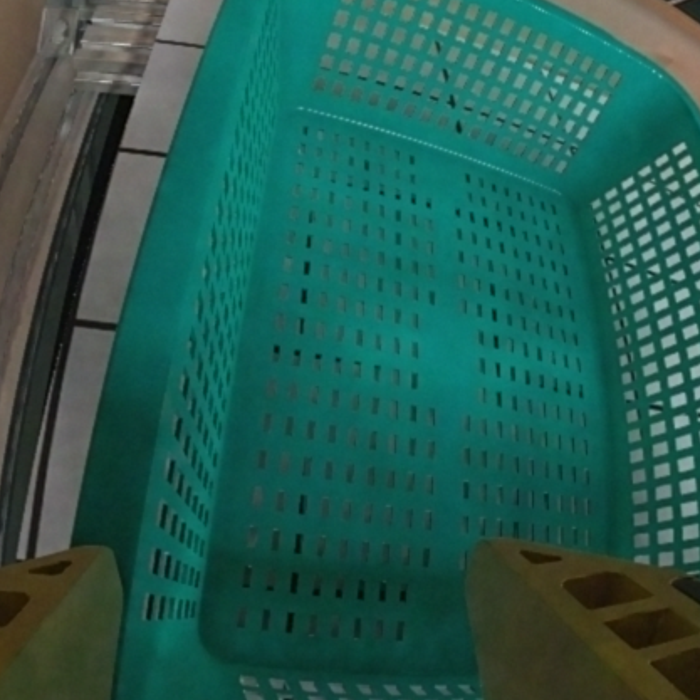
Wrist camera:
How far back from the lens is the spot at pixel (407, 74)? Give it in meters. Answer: About 0.288 meters from the camera.
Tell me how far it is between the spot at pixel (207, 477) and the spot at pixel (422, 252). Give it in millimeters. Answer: It comes to 164 millimeters.
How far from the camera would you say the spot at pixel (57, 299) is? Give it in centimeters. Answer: That's 100.0 centimeters.
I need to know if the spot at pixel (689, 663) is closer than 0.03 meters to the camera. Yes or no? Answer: no
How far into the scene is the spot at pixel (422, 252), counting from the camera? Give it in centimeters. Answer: The camera is 28.6 centimeters from the spot at pixel (422, 252).
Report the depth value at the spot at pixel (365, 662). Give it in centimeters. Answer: Somewhere near 19.5 centimeters.
